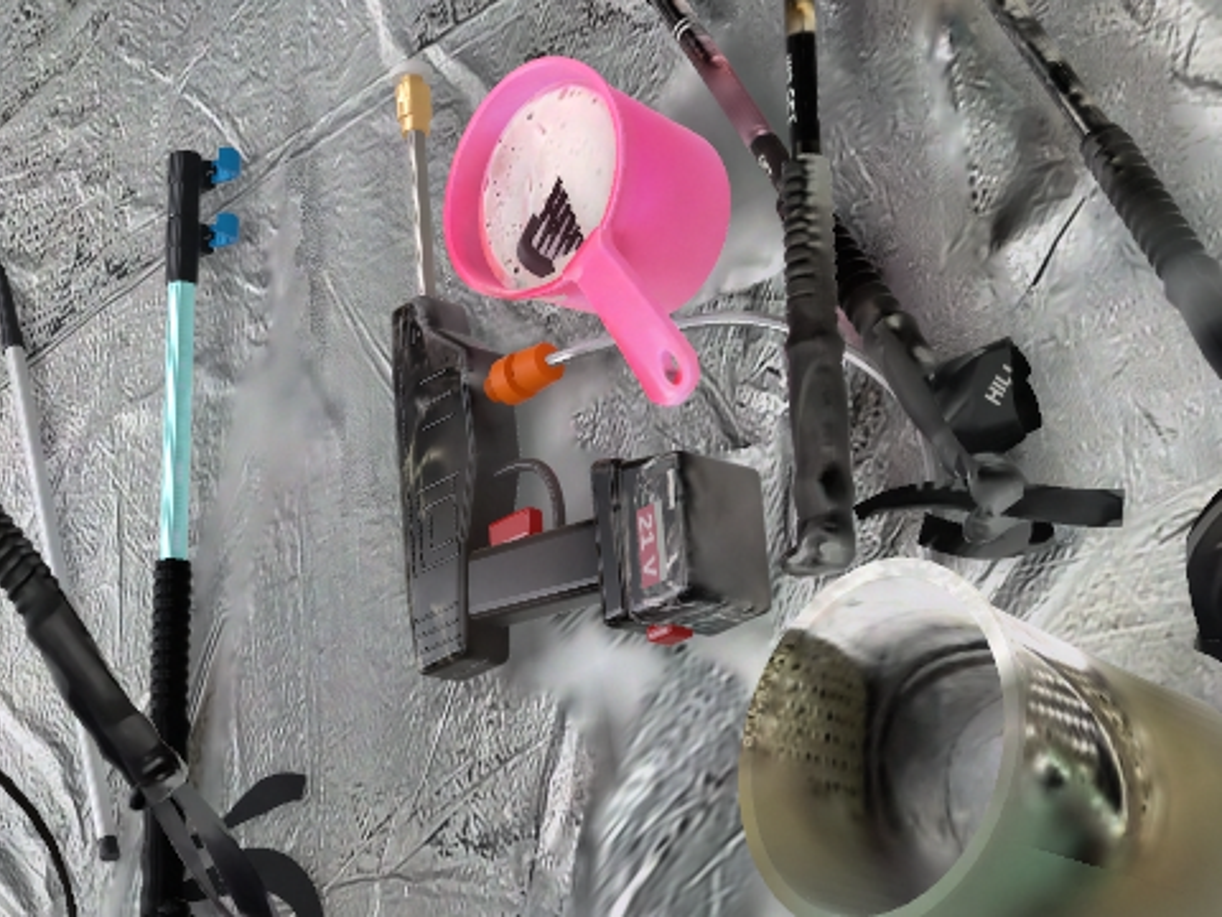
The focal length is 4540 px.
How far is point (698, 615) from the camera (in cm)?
255.1
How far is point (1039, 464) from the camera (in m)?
2.441
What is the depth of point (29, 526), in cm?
310.7
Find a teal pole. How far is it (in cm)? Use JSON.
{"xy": [174, 523], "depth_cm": 294.9}
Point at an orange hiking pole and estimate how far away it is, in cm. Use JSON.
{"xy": [21, 569], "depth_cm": 275.6}
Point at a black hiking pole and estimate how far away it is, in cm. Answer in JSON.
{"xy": [808, 408], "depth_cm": 247.9}
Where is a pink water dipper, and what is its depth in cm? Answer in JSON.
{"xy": [502, 169], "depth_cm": 267.2}
